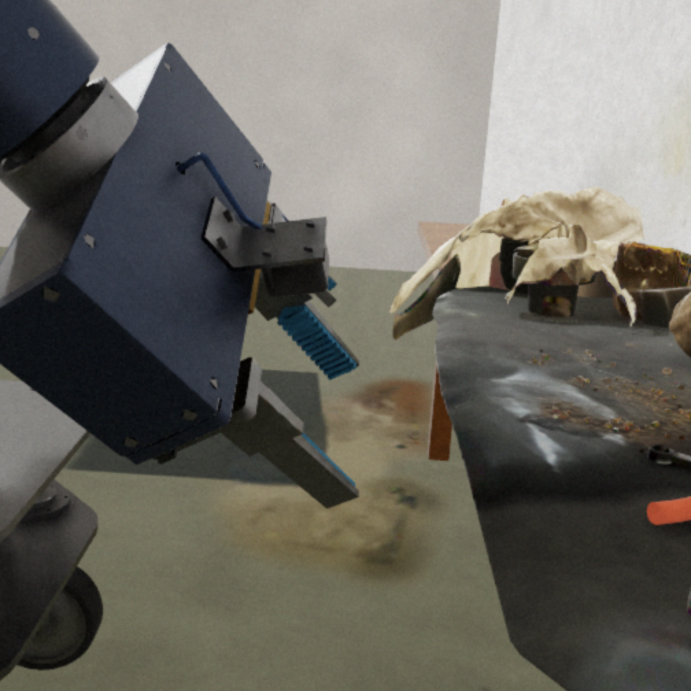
the crumpled beige cloth at 579,221 depth: 113.0 centimeters
the crumpled beige cloth at 579,221 → point 495,469 length: 67.7 centimeters
the orange handled pliers at 668,512 distance to camera: 47.7 centimeters
the short dark cylinder at 560,300 vs the ring wrench at 668,455 depth delta: 43.2 centimeters
